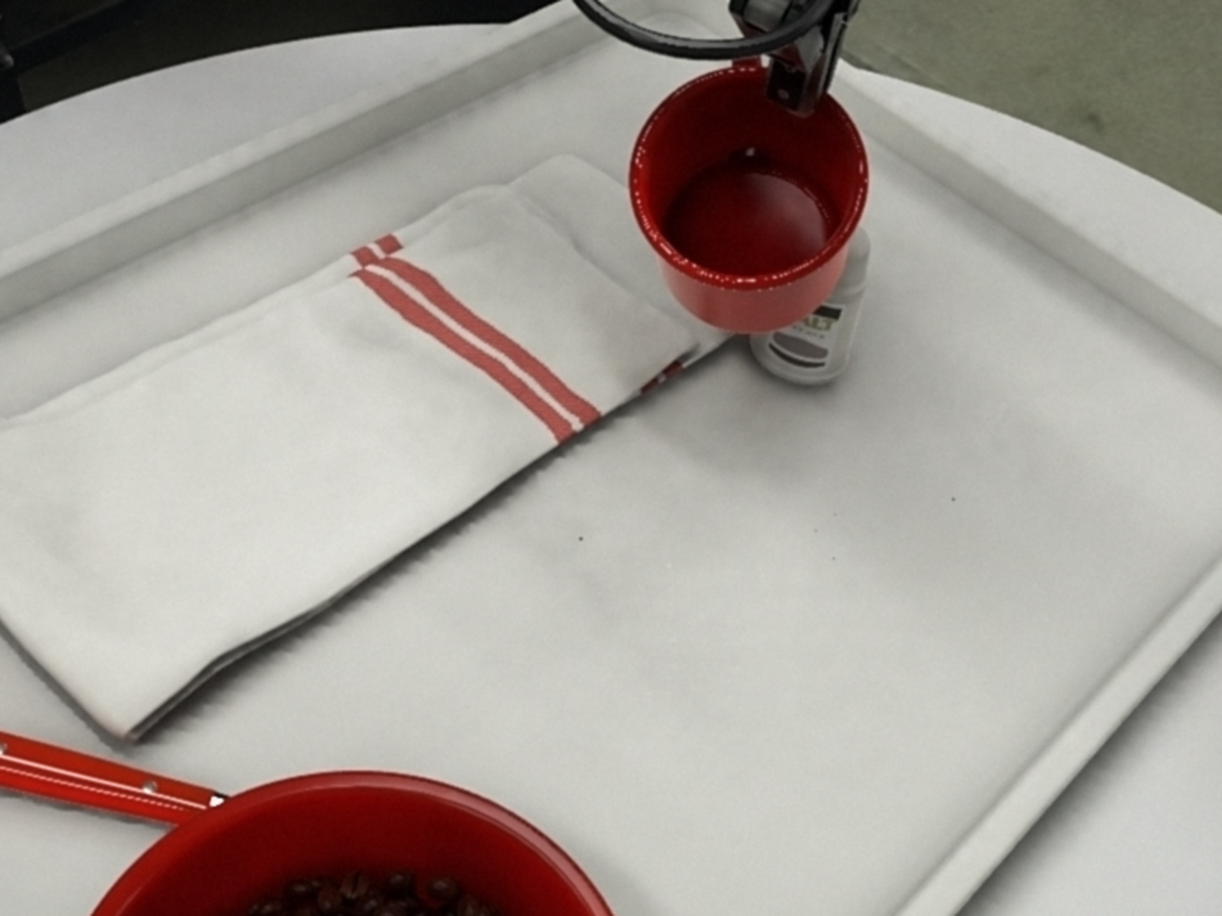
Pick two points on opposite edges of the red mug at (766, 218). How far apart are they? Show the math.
Physical span ≈ 10.8 cm
Edges: (701, 75), (810, 313)
Span in pixels = √((810 − 701)² + (313 − 75)²) = 262 px
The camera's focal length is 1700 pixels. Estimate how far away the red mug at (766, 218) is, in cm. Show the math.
Distance from the camera = focal length × physical span / span in pixels = 1700 × 10.8 / 262 = 70.1 cm
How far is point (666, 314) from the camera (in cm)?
75.3
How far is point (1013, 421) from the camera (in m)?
0.771
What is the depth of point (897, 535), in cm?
71.0
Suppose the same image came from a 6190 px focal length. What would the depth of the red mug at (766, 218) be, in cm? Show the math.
Distance from the camera = focal length × physical span / span in pixels = 6190 × 10.8 / 262 = 255.2 cm
